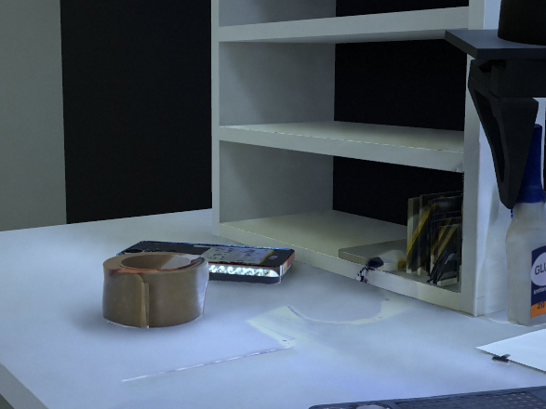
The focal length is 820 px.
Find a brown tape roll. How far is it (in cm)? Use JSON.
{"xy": [136, 304], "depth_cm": 63.6}
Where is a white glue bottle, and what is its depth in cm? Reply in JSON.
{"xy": [531, 268], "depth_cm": 48.9}
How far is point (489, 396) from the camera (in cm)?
49.9
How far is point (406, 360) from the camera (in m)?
0.569
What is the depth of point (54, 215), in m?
1.872
